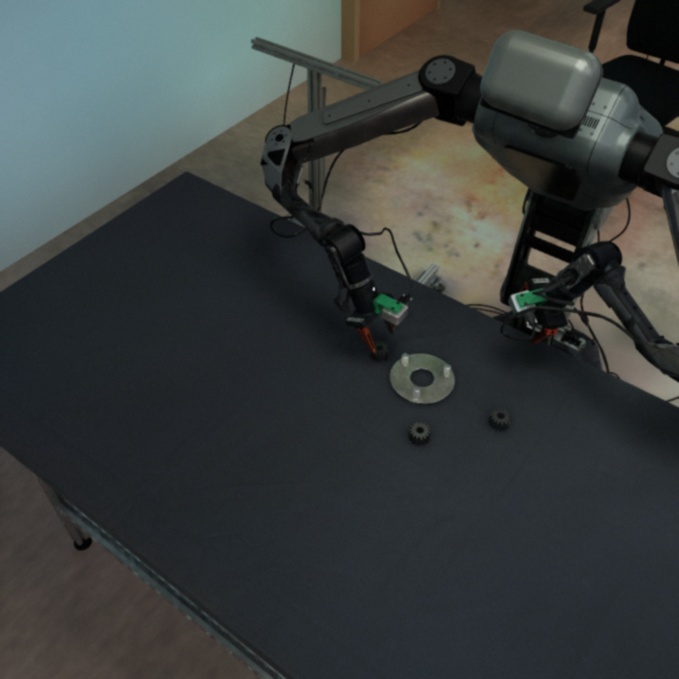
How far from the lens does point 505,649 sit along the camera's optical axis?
3.782 feet

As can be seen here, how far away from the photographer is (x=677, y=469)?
1.380 metres

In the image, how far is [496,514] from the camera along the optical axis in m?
1.317

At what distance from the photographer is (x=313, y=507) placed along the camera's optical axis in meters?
1.326

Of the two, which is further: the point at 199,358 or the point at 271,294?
the point at 271,294

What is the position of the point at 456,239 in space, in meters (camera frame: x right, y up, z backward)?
(0.530, 0.454, -3.253)

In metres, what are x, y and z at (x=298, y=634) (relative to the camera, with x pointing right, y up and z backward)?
(-0.067, -0.480, -1.170)

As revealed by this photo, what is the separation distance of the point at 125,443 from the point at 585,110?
3.396 ft

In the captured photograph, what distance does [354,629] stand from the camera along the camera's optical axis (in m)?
1.176

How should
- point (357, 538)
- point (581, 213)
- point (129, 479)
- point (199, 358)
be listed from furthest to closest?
1. point (581, 213)
2. point (199, 358)
3. point (129, 479)
4. point (357, 538)

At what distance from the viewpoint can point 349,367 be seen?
1.558 m

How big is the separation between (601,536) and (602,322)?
1.764 m

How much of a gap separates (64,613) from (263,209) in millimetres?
1303

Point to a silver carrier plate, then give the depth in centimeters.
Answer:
(404, 375), 153.2 centimeters

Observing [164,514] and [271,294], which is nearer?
[164,514]

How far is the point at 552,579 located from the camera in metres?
1.232

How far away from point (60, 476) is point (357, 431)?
57.9 centimetres

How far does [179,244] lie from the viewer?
6.040 feet
